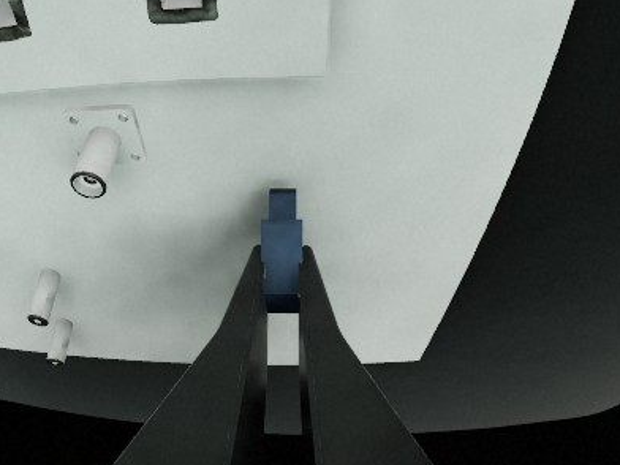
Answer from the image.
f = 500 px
The distance between the lens and the spot at <505, 109> is 10.6 centimeters.
The blue upright block at <287, 288> and the spot at <184, 49> sit about 5.4 centimeters from each other.
Of the blue upright block at <287, 288> and the spot at <358, 214>, the one sitting further away is the spot at <358, 214>.
distance from the spot at <481, 381> to the spot at <407, 446> is roughly 23.3 centimeters
Seen from the camera, the spot at <407, 446> lies at a depth of 7.0 centimeters.
The distance from the camera to the spot at <432, 369> is 25.3 centimeters.
The camera sees the spot at <139, 397> at a depth of 29.1 centimeters.
Of the two, the spot at <481, 381> and the spot at <184, 49>, the farther is the spot at <481, 381>.
